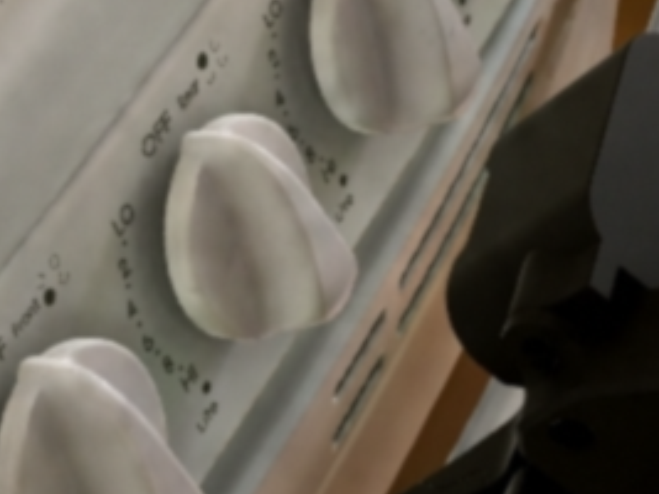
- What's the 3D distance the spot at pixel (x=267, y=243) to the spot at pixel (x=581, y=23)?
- 300 mm
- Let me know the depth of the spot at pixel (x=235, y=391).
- 584 mm
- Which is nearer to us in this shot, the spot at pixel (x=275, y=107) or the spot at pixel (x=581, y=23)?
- the spot at pixel (x=275, y=107)
